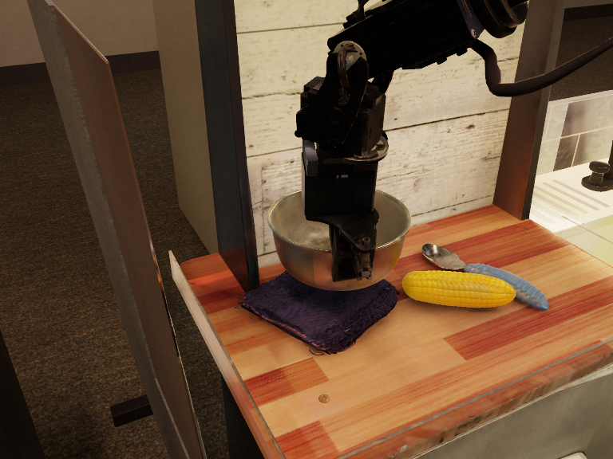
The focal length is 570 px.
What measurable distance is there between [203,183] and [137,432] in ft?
1.949

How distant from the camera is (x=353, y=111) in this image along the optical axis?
1.044ft

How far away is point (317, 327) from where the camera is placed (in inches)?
18.12

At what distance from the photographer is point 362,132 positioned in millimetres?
332

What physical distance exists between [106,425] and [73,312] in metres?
0.382

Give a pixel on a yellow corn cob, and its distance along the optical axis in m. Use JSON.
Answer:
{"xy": [433, 289], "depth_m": 0.491}

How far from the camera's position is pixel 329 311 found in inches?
18.63

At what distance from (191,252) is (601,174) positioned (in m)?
1.112

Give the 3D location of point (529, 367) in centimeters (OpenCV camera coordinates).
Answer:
(17.3, 10.7, 43.9)

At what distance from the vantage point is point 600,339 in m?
0.467

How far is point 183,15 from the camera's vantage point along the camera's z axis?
1198 millimetres

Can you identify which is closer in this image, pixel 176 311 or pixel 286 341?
pixel 286 341

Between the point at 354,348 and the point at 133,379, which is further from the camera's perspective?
the point at 133,379

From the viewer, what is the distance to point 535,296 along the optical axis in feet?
1.643

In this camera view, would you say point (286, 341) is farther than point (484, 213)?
No

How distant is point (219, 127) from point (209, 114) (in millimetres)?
28

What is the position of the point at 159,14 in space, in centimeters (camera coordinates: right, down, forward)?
(-36.1, -52.8, 138.9)

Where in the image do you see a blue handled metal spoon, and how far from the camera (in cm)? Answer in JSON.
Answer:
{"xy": [534, 299], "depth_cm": 49.9}

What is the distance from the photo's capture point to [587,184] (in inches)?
27.96
